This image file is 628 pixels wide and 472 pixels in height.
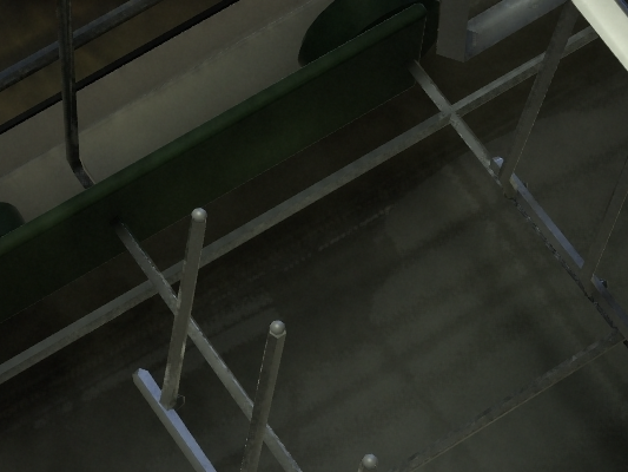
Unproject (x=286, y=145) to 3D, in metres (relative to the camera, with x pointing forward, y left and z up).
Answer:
(0.675, 0.006, 0.021)

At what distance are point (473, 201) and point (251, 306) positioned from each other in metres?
0.065

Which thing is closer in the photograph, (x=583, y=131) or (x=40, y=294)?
(x=40, y=294)

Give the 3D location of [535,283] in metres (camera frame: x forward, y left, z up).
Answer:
(0.730, -0.056, -0.012)

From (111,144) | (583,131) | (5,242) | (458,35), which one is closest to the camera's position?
(458,35)

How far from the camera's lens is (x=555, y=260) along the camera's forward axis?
73.4cm

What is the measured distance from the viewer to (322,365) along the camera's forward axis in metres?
0.716

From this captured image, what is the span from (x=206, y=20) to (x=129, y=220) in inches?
4.07

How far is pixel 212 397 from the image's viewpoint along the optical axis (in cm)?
71.1

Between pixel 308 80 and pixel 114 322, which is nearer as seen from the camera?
pixel 308 80

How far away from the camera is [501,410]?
634 millimetres

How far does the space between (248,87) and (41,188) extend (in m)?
0.057

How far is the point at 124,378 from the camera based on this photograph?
71.1 centimetres

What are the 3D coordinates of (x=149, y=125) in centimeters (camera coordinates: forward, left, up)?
(69.7, 4.0, 2.7)

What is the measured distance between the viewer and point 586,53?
0.754m

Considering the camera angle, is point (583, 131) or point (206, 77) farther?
point (583, 131)

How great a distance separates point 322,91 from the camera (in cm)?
66.1

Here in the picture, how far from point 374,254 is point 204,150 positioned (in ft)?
0.312

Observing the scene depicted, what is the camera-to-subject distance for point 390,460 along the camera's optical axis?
706 mm

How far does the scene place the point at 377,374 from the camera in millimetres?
716

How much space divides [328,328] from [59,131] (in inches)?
3.32

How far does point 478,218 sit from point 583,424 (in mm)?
62

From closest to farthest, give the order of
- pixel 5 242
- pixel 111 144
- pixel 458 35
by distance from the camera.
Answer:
pixel 458 35
pixel 5 242
pixel 111 144
